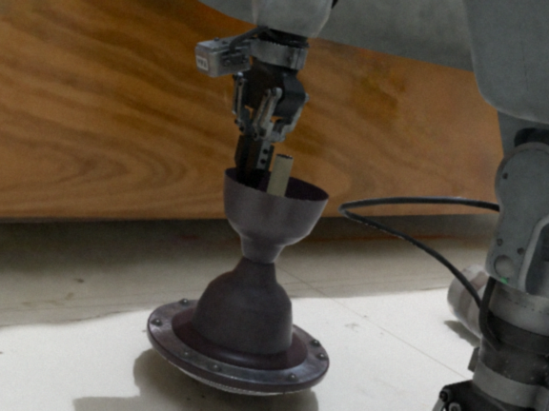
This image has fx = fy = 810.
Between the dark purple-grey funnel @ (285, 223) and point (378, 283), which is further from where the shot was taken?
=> point (378, 283)
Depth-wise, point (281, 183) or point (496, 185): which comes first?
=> point (496, 185)
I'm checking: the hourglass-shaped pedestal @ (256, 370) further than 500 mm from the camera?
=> yes
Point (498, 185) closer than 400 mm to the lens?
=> no
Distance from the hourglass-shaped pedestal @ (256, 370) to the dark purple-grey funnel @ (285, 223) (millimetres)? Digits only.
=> 148
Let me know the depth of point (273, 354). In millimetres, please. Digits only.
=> 815
